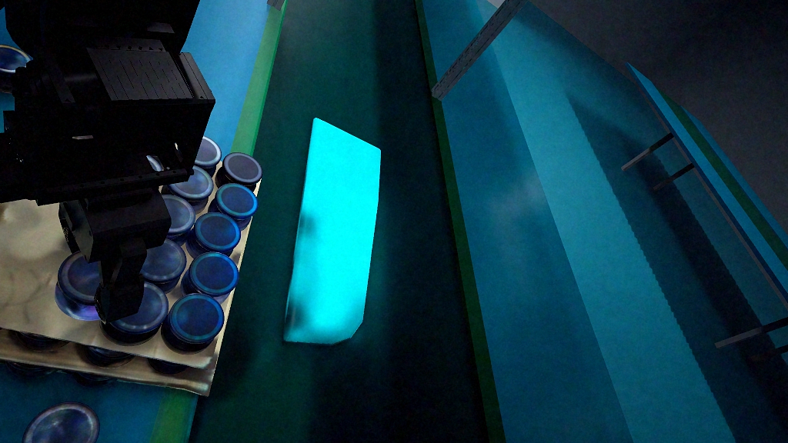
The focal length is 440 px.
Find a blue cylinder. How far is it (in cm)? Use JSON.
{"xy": [212, 238], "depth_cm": 57.8}
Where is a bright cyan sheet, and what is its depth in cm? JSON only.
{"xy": [330, 232], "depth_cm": 88.4}
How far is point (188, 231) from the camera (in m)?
0.594
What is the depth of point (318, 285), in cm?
79.6
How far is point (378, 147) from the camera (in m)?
1.175
